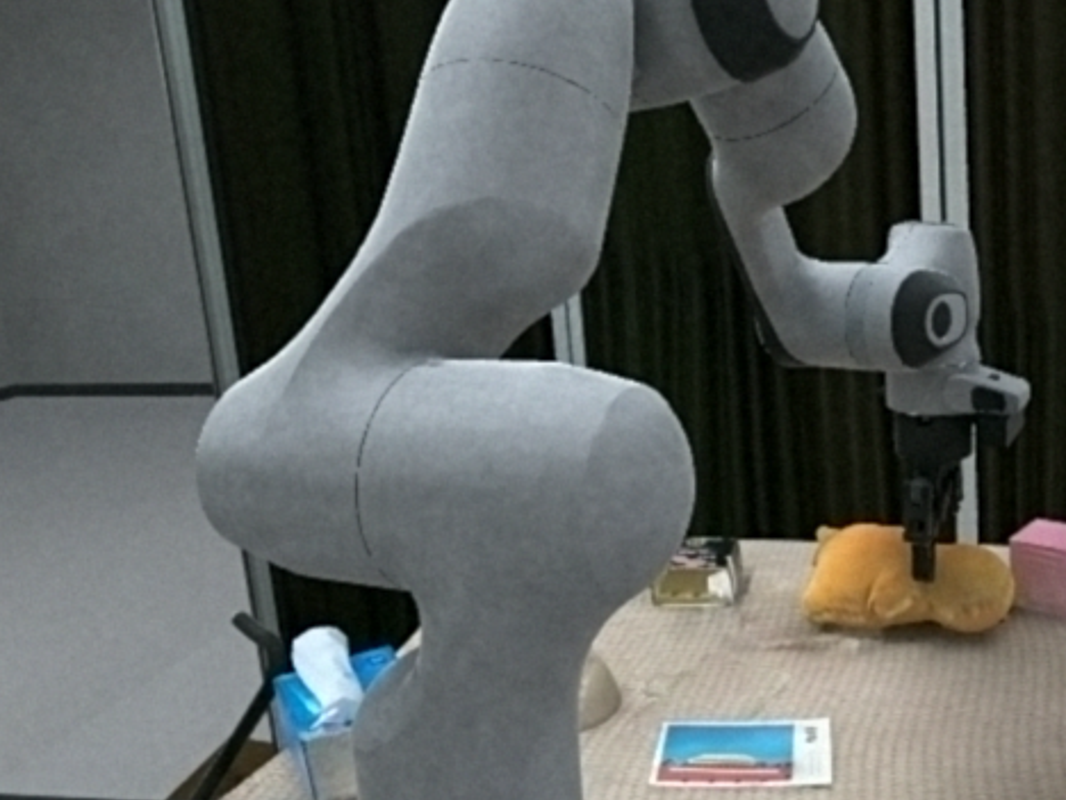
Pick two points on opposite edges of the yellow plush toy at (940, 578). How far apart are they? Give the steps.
True size ≈ 19.5 cm
Endpoints: (813, 575), (1013, 580)
Apparent size = √((1013 − 813)² + (580 − 575)²) = 200 px
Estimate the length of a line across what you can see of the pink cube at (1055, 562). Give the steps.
True size ≈ 9.8 cm
Endpoints: (1053, 615), (1057, 521)
Apparent size = √((1057 − 1053)² + (615 − 521)²) = 94 px
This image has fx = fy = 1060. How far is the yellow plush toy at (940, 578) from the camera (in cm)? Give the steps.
Depth = focal length × true size / apparent size = 1060 × 19.5 / 200 = 103.3 cm
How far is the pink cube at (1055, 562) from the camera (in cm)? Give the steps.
Depth = focal length × true size / apparent size = 1060 × 9.8 / 94 = 110.5 cm
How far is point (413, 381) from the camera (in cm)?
47.5
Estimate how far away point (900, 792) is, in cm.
80.5
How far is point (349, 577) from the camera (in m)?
0.494
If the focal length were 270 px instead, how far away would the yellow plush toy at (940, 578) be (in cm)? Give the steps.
Depth = focal length × true size / apparent size = 270 × 19.5 / 200 = 26.3 cm
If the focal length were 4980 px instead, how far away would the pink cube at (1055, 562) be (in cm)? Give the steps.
Depth = focal length × true size / apparent size = 4980 × 9.8 / 94 = 519.2 cm
